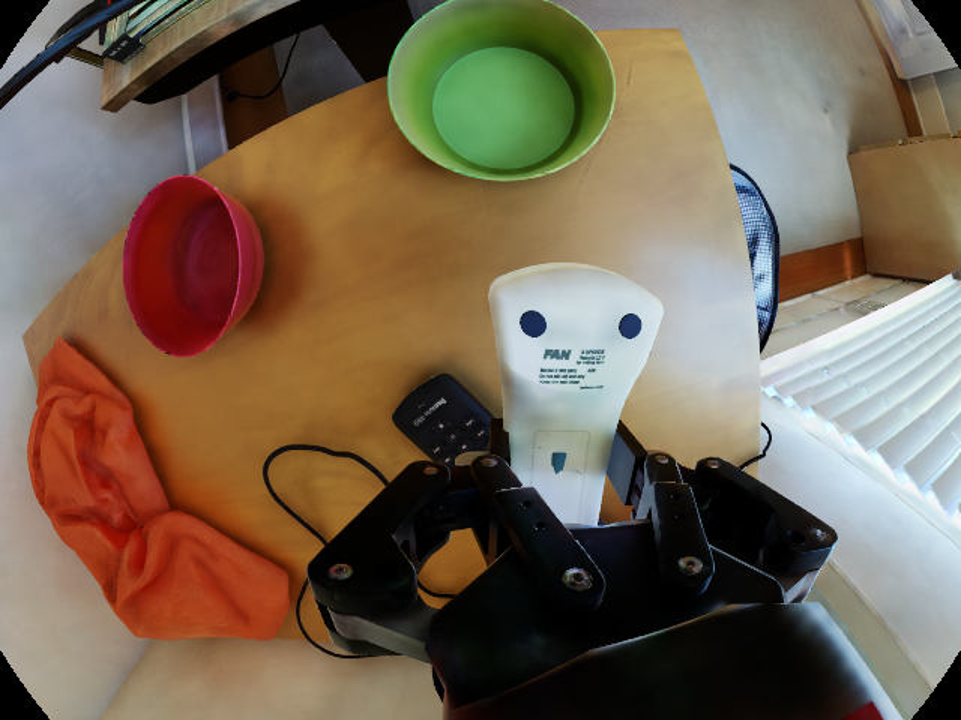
Input: In this image, is the orange towel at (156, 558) less than 20 centimeters from the tips of the fingers? True or false?
Output: False
Input: Quick sanity check: is the green bowl at (487, 95) closer than 40 centimeters to the end effector tips? True or false?
Output: True
